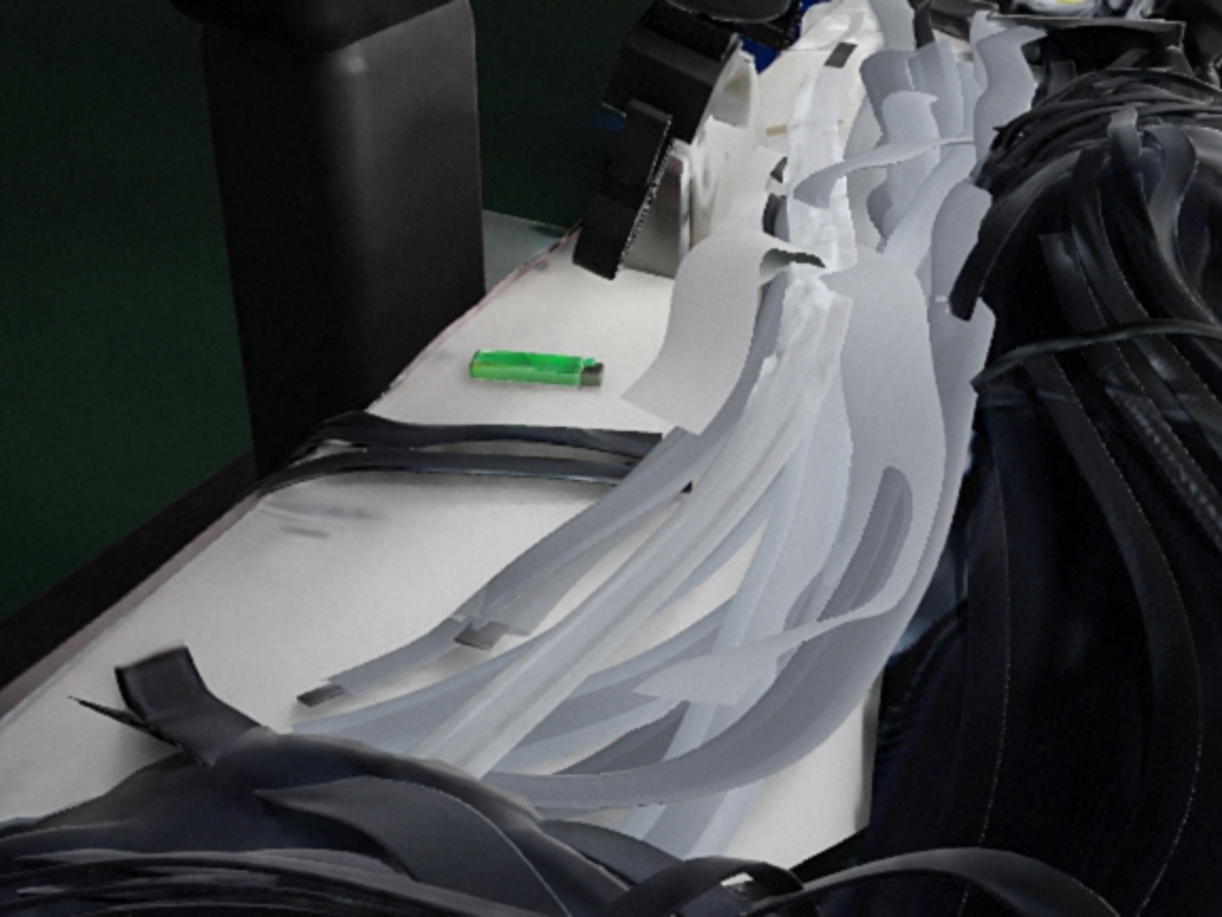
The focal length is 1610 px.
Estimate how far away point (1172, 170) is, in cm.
101.8
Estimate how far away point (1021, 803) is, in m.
0.670
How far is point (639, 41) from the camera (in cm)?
85.2
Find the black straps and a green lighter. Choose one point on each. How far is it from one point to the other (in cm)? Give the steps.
Black straps: pixel (385, 442), depth ≈ 89.1 cm
Green lighter: pixel (535, 372), depth ≈ 97.6 cm
Offset in the image plane ≈ 8.2 cm
Depth offset = 97.6 − 89.1 = 8.5 cm
Distance = √(offset in the image plane² + depth offset²) = √(8.2² + 8.5²) = 11.8 cm
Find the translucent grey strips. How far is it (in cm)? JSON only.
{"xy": [743, 470], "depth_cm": 78.5}
